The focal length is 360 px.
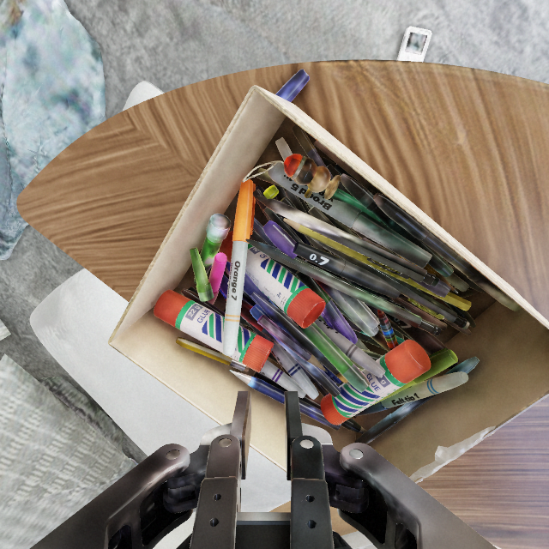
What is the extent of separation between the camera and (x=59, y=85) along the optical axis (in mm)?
766

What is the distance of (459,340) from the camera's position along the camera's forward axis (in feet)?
0.988

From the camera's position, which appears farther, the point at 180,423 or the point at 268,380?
the point at 180,423

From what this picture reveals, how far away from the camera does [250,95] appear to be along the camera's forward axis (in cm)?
17.7

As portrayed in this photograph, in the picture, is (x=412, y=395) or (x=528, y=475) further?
(x=528, y=475)

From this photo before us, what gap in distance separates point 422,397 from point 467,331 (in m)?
0.065

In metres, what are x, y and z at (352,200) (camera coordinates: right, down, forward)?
(0.052, -0.049, 0.237)

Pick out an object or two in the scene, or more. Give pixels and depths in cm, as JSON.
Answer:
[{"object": "marker", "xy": [235, 319], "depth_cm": 26.5}, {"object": "glue stick", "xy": [180, 310], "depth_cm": 28.7}]

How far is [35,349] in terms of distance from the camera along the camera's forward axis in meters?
1.160

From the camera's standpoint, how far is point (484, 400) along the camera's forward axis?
0.782 ft

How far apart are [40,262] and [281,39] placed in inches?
34.05

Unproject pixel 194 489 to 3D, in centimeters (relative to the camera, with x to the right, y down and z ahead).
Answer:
(-3.1, 8.2, 13.5)

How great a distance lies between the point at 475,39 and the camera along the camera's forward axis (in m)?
0.620

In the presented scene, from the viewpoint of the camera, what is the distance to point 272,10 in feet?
2.139

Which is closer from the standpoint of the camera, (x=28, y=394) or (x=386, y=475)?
(x=386, y=475)

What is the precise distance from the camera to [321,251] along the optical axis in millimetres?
253

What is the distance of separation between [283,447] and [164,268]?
0.168m

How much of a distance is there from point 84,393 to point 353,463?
130.9 cm
